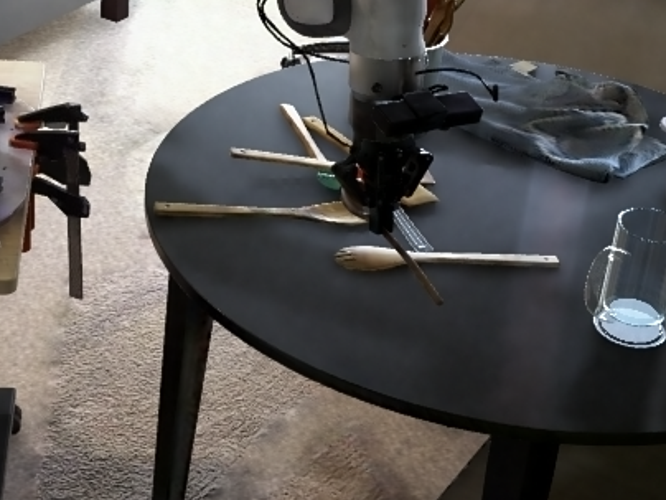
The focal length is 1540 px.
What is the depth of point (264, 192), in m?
2.145
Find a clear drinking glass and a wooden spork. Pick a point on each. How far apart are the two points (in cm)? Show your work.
Clear drinking glass: pixel (643, 284), depth: about 186.5 cm
Wooden spork: pixel (551, 259), depth: about 205.8 cm
Gap across the image: about 9.5 cm
Depth gap = 205.8 - 186.5 = 19.3 cm
Straight-line distance = sqrt(gap across the image^2 + depth gap^2) = sqrt(9.5^2 + 19.3^2) = 21.5 cm
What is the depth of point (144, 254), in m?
3.375
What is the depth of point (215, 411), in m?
2.914
